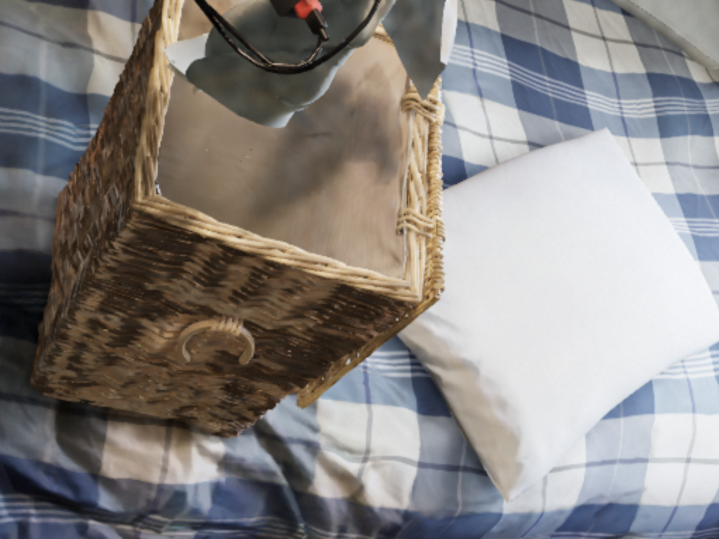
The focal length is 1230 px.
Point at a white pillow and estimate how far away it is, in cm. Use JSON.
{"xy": [546, 227], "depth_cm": 198.6}
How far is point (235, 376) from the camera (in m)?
1.493
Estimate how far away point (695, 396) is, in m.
2.131
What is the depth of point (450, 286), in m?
1.880
